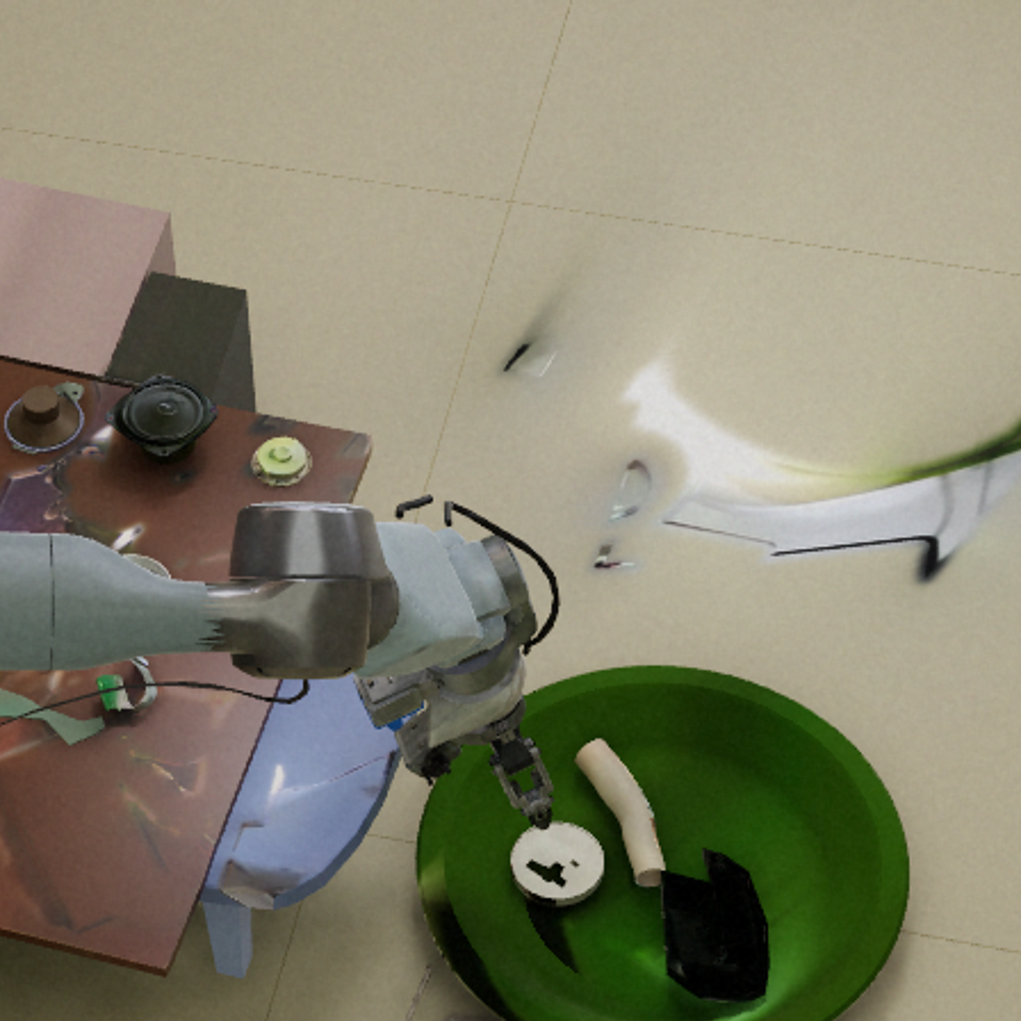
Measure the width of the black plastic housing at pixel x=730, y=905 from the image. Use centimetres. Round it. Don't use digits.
Nine centimetres
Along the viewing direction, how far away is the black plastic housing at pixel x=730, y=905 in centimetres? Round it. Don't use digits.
Two hundred sixty-three centimetres
